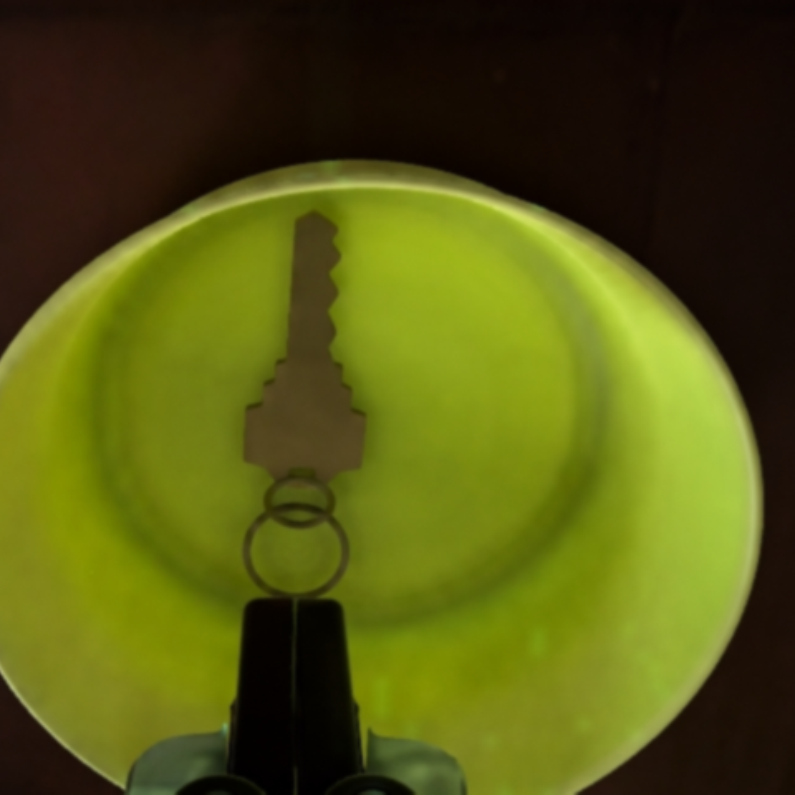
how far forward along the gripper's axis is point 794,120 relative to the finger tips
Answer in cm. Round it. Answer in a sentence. The forward offset of point 794,120 from the gripper's fingertips along the gripper's axis is 6cm.
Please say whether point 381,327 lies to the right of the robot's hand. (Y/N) Y
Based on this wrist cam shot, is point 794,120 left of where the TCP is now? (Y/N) N
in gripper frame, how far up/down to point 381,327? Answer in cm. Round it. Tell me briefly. It's 3cm up in the gripper's frame.
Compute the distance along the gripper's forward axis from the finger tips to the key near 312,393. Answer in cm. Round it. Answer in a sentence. Along where the gripper points, the separation between its tips and the key near 312,393 is 5cm.
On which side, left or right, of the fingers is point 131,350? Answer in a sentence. With respect to the fingers, point 131,350 is located on the left.
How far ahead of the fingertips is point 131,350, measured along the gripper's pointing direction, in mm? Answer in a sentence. Depth-wise, along the approach, point 131,350 lies in front of the fingers by 57mm.
